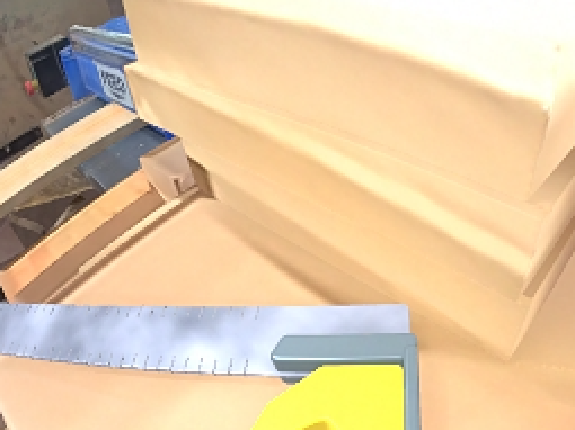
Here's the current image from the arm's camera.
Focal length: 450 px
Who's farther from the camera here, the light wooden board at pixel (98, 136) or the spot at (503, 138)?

The light wooden board at pixel (98, 136) is more distant.

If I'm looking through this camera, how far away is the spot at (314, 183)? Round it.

Approximately 0.13 metres.

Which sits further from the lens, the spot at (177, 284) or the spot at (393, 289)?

Looks like the spot at (177, 284).

